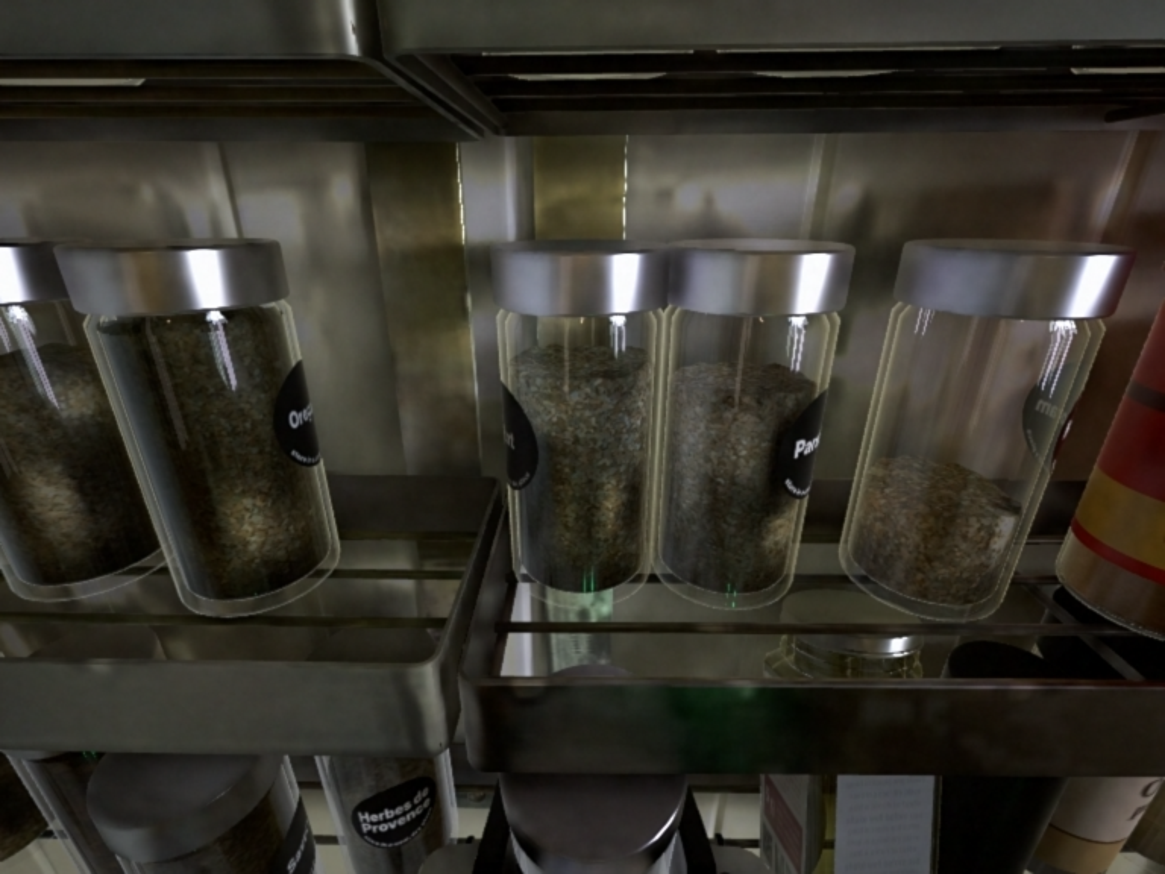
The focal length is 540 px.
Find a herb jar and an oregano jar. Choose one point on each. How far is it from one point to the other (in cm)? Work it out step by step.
Herb jar: pixel (607, 328), depth ≈ 11.6 cm
Oregano jar: pixel (246, 513), depth ≈ 13.2 cm
Gap across the image ≈ 9.7 cm
Depth gap = 13.2 − 11.6 = 1.6 cm
Total distance = √(gap across the image² + depth gap²) = √(9.7² + 1.6²) = 9.8 cm
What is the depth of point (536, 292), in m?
0.11
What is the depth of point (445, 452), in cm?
17.8
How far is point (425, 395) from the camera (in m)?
0.17
